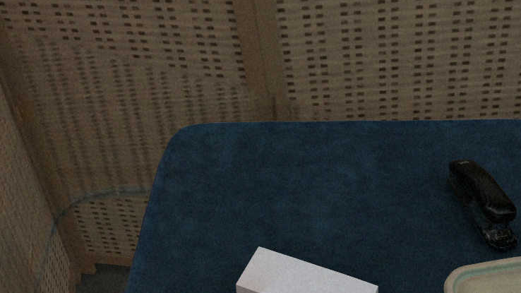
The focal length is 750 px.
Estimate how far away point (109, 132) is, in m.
1.51
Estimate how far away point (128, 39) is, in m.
1.33
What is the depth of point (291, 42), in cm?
127.6
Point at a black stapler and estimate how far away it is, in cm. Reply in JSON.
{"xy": [476, 198], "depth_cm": 80.0}
